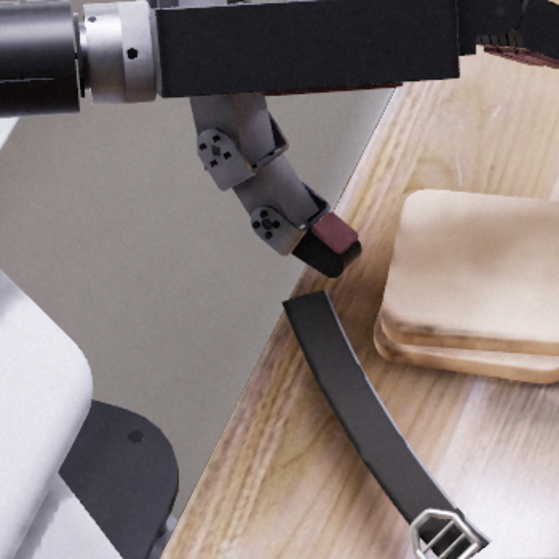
Question: how far past the surface at (x=374, y=395) is the surface at (x=189, y=325), depth-wise
Reply in plain English.
Answer: It's 47.6 inches farther away.

Question: What's the camera-distance offset of the surface at (x=543, y=305) beyond the surface at (x=275, y=67)? Reply in plain English.
Answer: Depth difference is 4.5 inches.

Question: What is the depth value of the surface at (x=189, y=216)? Reply in plain English.
Answer: I'd estimate 82.9 inches.

Question: Is the surface at (x=443, y=21) or the surface at (x=230, y=243) the nearer one? Reply in plain English.
Answer: That's the surface at (x=443, y=21).

